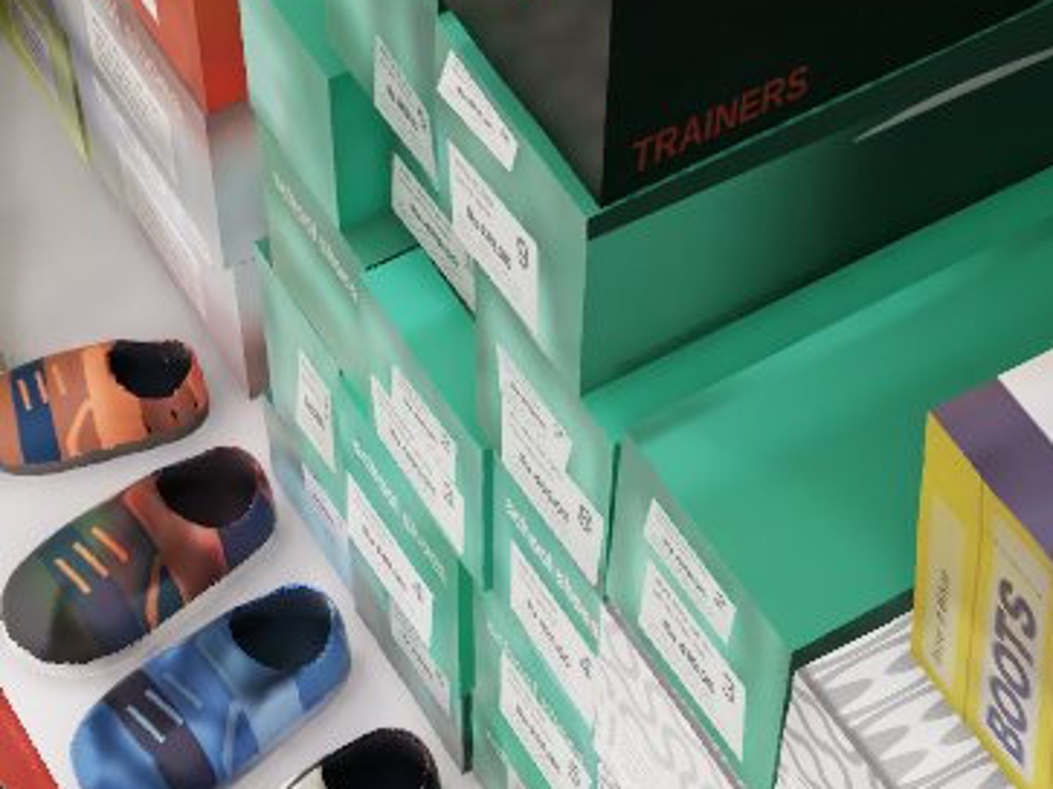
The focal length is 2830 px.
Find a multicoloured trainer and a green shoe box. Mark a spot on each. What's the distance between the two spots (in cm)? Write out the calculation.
Multicoloured trainer: pixel (47, 604), depth ≈ 141.0 cm
Green shoe box: pixel (433, 451), depth ≈ 118.1 cm
Offset in the image plane ≈ 22.9 cm
Depth offset = 141.0 - 118.1 = 22.9 cm
Total distance = sqrt(offset in the image plane^2 + depth offset^2) = sqrt(22.9^2 + 22.9^2) = 32.4 cm
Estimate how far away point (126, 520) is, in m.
1.416
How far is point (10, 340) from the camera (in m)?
1.534
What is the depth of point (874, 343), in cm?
98.2
